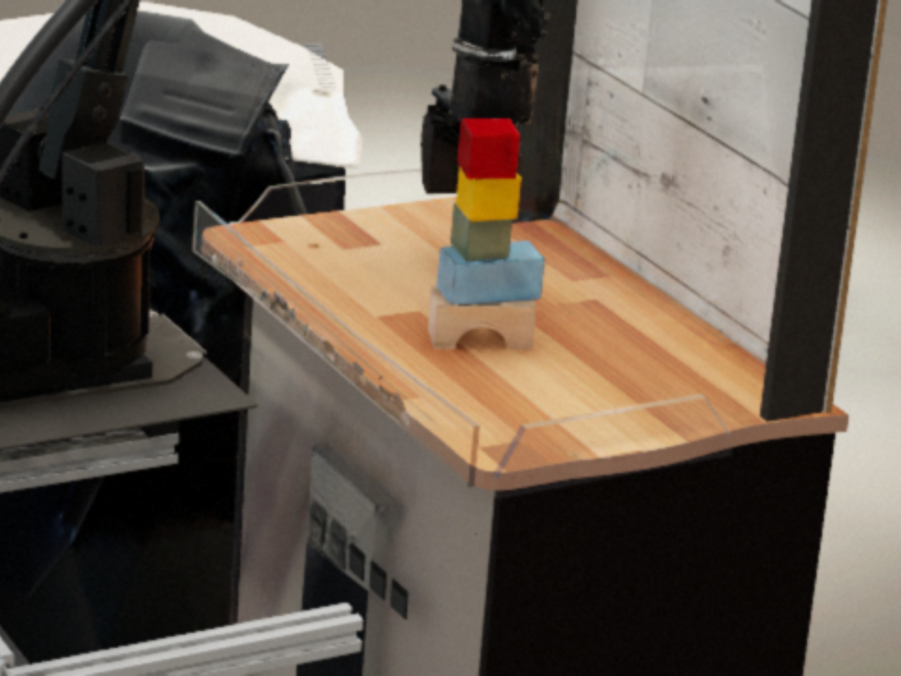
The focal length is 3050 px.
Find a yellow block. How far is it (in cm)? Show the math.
Position in the image: (485, 199)
Edges: (456, 193), (519, 199)
Apparent size = √((519 - 456)² + (199 - 193)²) = 63 px
True size ≈ 4.0 cm
Depth = focal length · true size / apparent size = 3050 · 4.0 / 63 = 193.7 cm
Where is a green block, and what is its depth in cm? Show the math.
Position in the image: (468, 246)
Edges: (450, 231), (510, 236)
Apparent size = √((510 - 450)² + (236 - 231)²) = 60 px
True size ≈ 3.8 cm
Depth = focal length · true size / apparent size = 3050 · 3.8 / 60 = 193.2 cm
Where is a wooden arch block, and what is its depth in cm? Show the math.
Position in the image: (519, 316)
Edges: (428, 317), (534, 324)
Apparent size = √((534 - 428)² + (324 - 317)²) = 106 px
True size ≈ 6.7 cm
Depth = focal length · true size / apparent size = 3050 · 6.7 / 106 = 192.8 cm
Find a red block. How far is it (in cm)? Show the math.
Position in the image: (481, 154)
Edges: (458, 149), (519, 149)
Apparent size = 519 - 458 = 61 px
True size ≈ 3.9 cm
Depth = focal length · true size / apparent size = 3050 · 3.9 / 61 = 195.0 cm
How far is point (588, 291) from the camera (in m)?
2.01
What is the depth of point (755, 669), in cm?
191.7
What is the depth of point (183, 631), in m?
2.38
